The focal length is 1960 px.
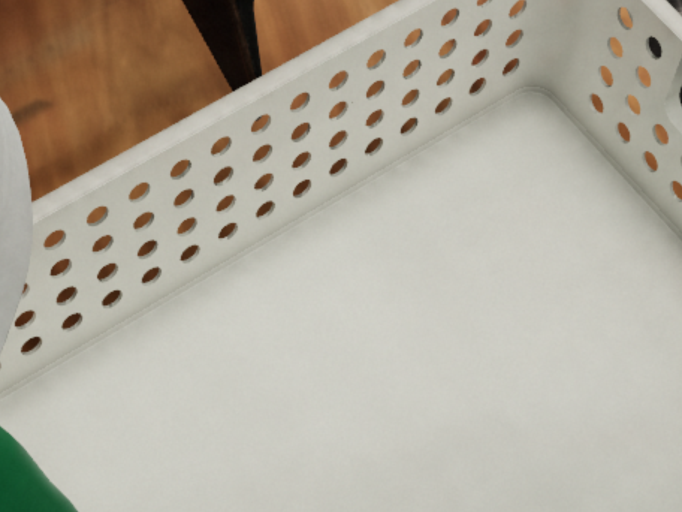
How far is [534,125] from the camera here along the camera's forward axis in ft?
2.291

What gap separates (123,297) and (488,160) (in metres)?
0.141

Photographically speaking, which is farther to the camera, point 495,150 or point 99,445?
point 495,150

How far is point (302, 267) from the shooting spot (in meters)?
0.664

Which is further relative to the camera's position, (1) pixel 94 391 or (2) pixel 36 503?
(1) pixel 94 391

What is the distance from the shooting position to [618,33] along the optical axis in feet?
2.133

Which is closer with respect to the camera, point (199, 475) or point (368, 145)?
point (199, 475)

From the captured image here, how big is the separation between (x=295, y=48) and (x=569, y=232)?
12.3cm

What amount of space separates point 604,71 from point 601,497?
0.171 metres

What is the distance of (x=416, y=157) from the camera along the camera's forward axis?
2.258 ft

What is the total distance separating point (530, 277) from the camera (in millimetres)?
666

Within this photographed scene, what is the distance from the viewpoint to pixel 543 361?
0.650 meters

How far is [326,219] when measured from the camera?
0.674 metres

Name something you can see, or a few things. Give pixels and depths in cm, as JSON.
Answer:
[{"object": "white plastic basket", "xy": [344, 451], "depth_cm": 63.0}]

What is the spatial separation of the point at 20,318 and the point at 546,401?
0.176 m

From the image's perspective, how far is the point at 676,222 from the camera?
2.210ft

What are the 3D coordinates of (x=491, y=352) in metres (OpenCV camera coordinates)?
(0.050, 0.032, 0.650)

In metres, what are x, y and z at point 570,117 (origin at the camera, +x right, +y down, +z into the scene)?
(0.082, -0.050, 0.699)
